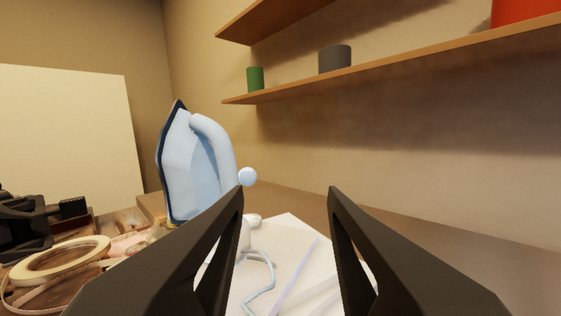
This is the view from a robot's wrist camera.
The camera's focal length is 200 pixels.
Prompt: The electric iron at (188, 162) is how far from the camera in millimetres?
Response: approx. 320 mm

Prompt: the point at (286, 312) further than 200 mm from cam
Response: yes

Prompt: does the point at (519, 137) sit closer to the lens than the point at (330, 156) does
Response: yes

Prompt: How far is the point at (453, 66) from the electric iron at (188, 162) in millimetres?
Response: approx. 808 mm

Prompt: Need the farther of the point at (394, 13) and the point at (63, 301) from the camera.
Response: the point at (394, 13)

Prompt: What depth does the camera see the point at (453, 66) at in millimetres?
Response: approx. 636 mm

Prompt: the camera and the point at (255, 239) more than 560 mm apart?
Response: no

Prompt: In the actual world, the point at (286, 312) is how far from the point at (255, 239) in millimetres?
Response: approx. 146 mm

